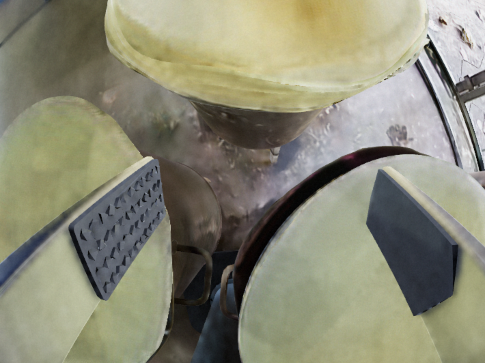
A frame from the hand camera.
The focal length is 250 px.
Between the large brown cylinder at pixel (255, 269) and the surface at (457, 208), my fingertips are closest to the large brown cylinder at pixel (255, 269).
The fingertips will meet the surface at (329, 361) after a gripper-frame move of 2.8 inches to the right, 8.7 inches down and 1.6 inches forward.
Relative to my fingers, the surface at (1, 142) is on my left.
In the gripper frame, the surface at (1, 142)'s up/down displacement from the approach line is 0.6 inches up.
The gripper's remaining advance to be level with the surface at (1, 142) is 5.3 inches.
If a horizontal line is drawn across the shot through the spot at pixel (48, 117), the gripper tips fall below it.
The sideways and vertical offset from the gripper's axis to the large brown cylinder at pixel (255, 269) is 0.5 inches to the left and 5.1 inches down.
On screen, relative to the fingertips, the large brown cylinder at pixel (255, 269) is lower.
